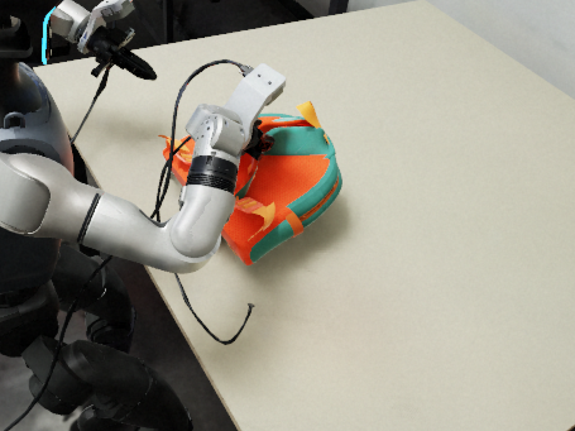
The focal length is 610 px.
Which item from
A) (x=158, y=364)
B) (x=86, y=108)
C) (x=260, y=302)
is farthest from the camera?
(x=158, y=364)

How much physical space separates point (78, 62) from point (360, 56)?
67.9 cm

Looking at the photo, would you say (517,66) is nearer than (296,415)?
No

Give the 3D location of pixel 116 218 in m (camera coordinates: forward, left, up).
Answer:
(0.700, 0.190, -0.002)

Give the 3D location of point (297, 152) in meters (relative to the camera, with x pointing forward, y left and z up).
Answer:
(1.019, -0.018, 0.106)

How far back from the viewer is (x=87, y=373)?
0.987 meters

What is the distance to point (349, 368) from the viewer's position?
881 millimetres

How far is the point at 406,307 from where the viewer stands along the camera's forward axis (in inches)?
38.16

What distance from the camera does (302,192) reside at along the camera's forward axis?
97.4 centimetres

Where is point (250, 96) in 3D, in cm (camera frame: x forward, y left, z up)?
(86.0, 5.1, 16.8)

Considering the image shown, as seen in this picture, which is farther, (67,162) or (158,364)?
(158,364)

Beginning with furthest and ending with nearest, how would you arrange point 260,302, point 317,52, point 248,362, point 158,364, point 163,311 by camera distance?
point 163,311 → point 158,364 → point 317,52 → point 260,302 → point 248,362

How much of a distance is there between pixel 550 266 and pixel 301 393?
52.5cm

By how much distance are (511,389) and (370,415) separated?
0.218m

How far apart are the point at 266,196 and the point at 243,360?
9.98 inches

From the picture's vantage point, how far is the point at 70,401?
0.983m

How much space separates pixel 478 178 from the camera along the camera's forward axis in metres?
1.228

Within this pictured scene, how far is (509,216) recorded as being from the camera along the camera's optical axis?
115.1cm

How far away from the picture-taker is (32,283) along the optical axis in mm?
903

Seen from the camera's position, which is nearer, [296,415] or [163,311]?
[296,415]

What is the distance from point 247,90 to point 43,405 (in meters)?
0.575

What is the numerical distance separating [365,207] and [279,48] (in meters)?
0.599

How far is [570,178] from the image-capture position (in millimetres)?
1258
